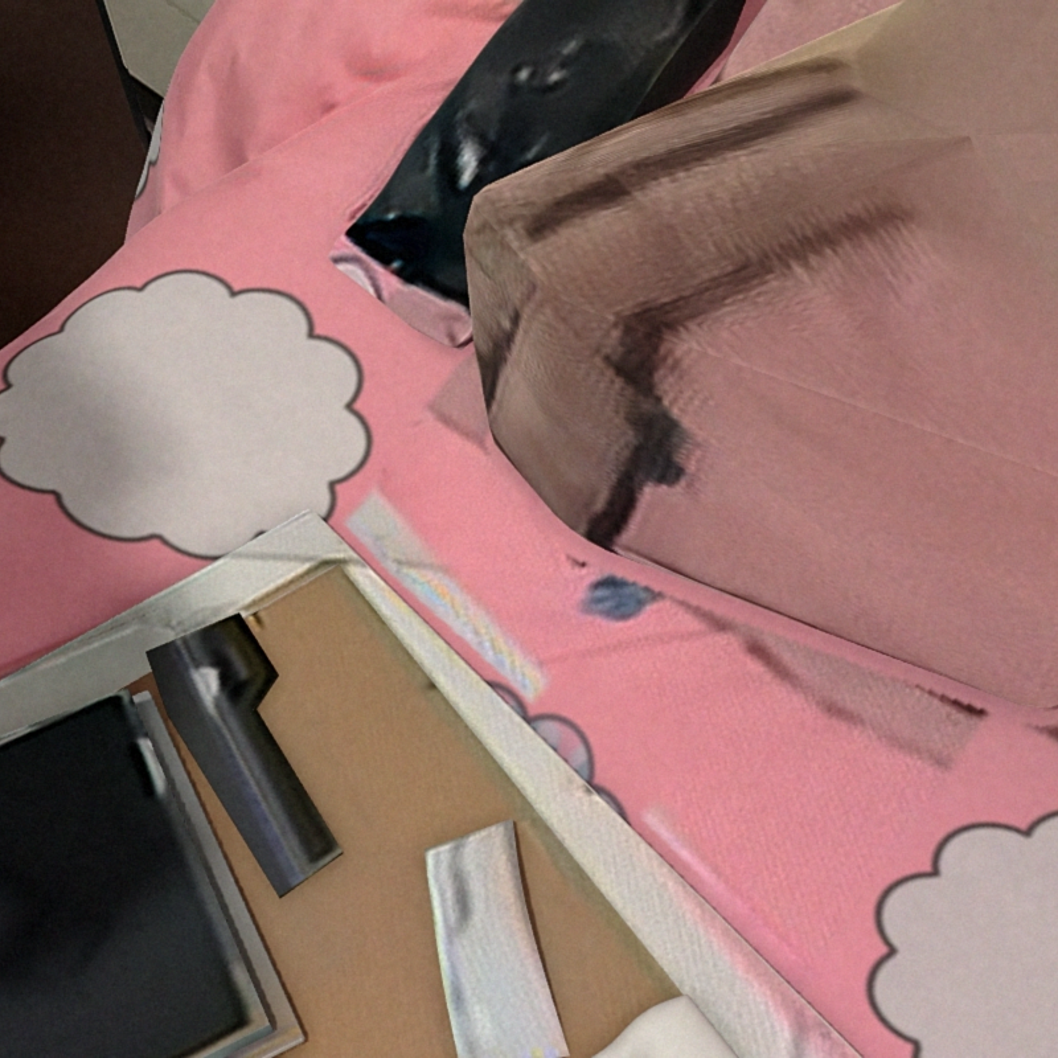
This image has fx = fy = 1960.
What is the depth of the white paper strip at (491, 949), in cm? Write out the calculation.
Physical span: about 4.4 cm
Opposite edges: (439, 962), (534, 939)
Apparent span = sqrt((534 - 439)^2 + (962 - 939)^2) = 98 px
Distance from the camera = focal length * physical span / apparent span = 1960 * 4.4 / 98 = 88.0 cm
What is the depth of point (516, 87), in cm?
112.3
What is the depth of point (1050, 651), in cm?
92.5
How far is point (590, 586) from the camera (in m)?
1.03
